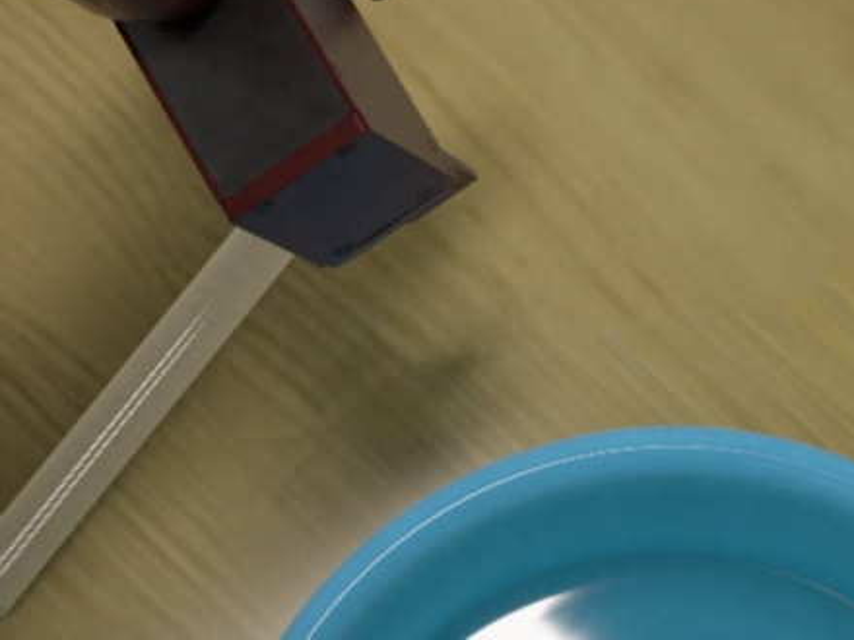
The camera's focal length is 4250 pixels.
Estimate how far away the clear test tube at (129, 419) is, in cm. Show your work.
Actual size ≈ 2.0 cm
Edge pixels: (99, 395), (149, 435)
Size in pixels = √((149 − 99)² + (435 − 395)²) = 64 px
Depth = focal length × actual size ÷ size in pixels = 4250 × 2.0 ÷ 64 = 132.8 cm
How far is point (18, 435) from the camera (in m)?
1.316
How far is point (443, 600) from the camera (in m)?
1.263
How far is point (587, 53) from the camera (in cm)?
136.4
